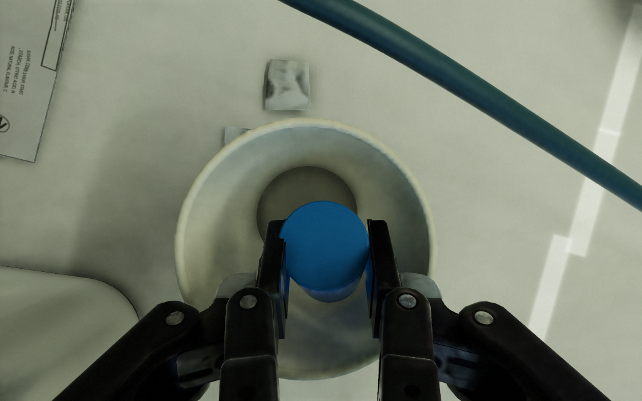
Q: What's the z-distance of the blue cylinder at x=326, y=256 from the camera (metres)?
A: The blue cylinder at x=326, y=256 sits 0.141 m from the camera.
Q: Which is closer to where the photo was taken from, point x=340, y=166 or point x=577, y=10?
A: Of point x=340, y=166 and point x=577, y=10, nearest the camera position is point x=340, y=166.
Q: Would you say point x=215, y=115 or point x=227, y=210 is farther from the camera?
A: Comparing how far point x=215, y=115 and point x=227, y=210 are from the camera, the farther is point x=215, y=115.
Q: Does point x=190, y=236 appear closer to the camera than point x=74, y=146 in this picture? True or false?
A: true
Q: For this image, determine the depth of point x=343, y=69. Use metres.
A: The depth of point x=343, y=69 is 0.256 m.
Q: Checking: how far is point x=577, y=10 from the blue cylinder at x=326, y=256 (metres)?
A: Point x=577, y=10 and the blue cylinder at x=326, y=256 are 0.229 m apart.
Q: how far point x=190, y=236 from point x=340, y=166
Use metres.
A: As the crow flies, point x=190, y=236 to point x=340, y=166 is 0.094 m.
